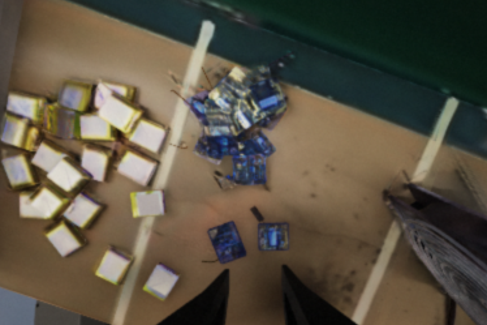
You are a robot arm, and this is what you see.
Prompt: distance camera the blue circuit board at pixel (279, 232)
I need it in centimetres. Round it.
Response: 21 cm

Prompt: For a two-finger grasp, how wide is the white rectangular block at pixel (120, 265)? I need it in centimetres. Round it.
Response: 3 cm

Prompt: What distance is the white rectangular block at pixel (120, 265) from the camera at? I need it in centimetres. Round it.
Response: 21 cm

